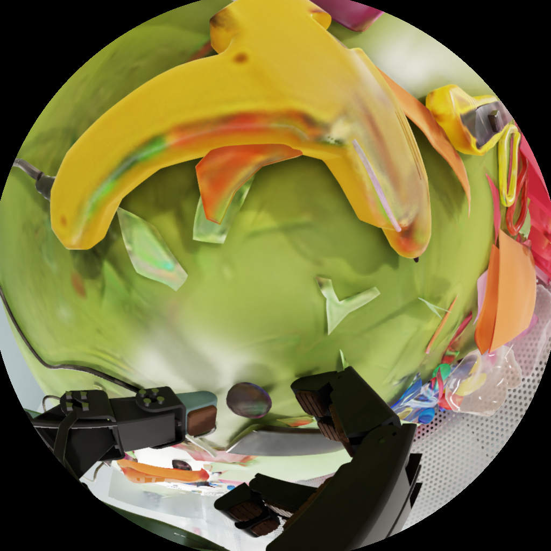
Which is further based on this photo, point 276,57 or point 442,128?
point 442,128

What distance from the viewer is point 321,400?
8.0 centimetres

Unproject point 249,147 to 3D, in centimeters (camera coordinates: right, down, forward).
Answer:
(-0.7, -3.2, 4.2)

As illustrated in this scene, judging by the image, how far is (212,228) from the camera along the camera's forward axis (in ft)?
0.200

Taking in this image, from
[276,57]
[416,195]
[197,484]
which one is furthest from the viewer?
[197,484]

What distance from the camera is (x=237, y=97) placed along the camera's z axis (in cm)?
3.0

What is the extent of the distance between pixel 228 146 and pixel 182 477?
27.1 centimetres

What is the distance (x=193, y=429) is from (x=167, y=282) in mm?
78

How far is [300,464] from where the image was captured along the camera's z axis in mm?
194

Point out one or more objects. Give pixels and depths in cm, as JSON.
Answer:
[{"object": "yellow glue gun", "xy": [291, 53], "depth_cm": 2.5}, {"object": "orange paper strip", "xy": [457, 164], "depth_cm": 5.2}, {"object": "dark brown ovoid", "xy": [239, 398], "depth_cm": 8.6}, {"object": "orange paper sheet", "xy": [489, 325], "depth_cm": 10.2}, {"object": "green paper scrap", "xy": [351, 304], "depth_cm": 8.3}, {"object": "yellow utility knife", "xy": [456, 146], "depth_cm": 5.1}]

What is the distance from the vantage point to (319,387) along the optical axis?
82 mm

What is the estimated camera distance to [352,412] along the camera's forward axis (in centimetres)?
5.2

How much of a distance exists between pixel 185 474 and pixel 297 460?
0.149 m

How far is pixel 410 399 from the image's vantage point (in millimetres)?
137

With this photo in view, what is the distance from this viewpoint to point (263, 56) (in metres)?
0.024

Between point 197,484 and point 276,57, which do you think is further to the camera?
point 197,484

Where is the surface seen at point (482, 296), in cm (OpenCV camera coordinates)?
(18.1, 1.9, 10.2)

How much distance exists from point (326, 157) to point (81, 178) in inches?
2.76
